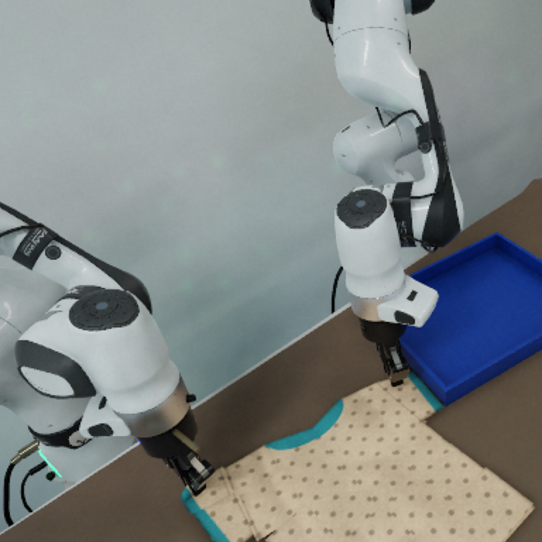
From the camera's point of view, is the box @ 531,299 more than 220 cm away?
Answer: No
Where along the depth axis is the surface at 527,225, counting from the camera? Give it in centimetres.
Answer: Approximately 111.0 cm
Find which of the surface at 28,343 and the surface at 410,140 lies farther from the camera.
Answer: The surface at 410,140
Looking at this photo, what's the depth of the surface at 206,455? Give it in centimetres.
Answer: Approximately 86.8 cm
